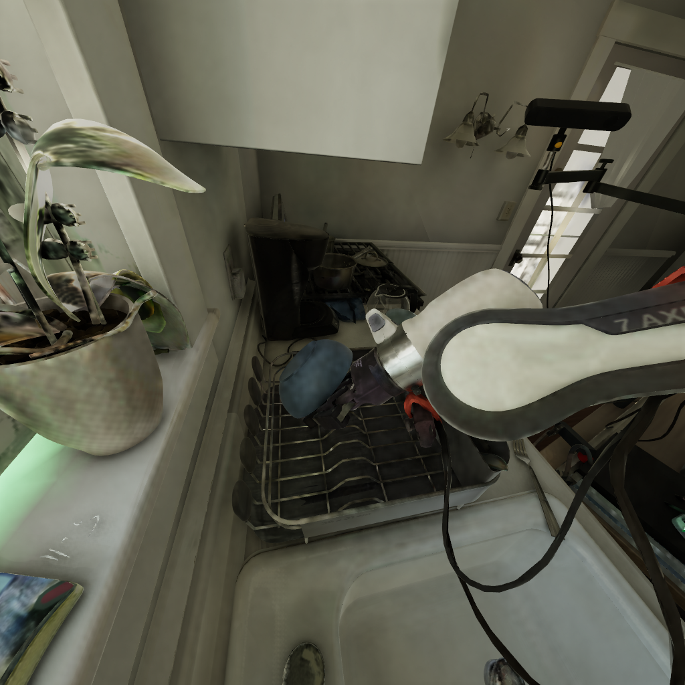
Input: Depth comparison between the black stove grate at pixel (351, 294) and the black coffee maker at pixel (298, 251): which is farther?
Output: black stove grate
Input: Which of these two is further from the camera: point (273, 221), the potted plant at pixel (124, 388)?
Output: point (273, 221)
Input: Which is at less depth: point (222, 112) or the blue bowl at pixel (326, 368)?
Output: point (222, 112)
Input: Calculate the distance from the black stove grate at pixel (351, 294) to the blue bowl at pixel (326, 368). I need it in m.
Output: 0.611
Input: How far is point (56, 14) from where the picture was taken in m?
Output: 0.145
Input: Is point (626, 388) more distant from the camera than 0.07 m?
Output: Yes
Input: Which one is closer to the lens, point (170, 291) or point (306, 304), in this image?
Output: point (170, 291)
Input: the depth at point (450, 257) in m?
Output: 1.849
